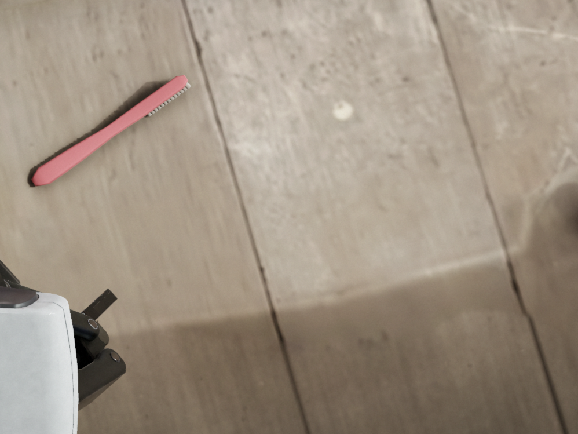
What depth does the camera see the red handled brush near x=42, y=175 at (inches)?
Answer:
46.8 inches
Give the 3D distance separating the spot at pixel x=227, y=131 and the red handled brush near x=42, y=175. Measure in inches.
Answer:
5.4 inches
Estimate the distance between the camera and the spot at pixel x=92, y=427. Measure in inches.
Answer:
46.1 inches
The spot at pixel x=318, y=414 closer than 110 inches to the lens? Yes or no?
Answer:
yes
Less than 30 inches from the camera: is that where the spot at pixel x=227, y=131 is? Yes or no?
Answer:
no
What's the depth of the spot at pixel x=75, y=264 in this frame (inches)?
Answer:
46.8 inches
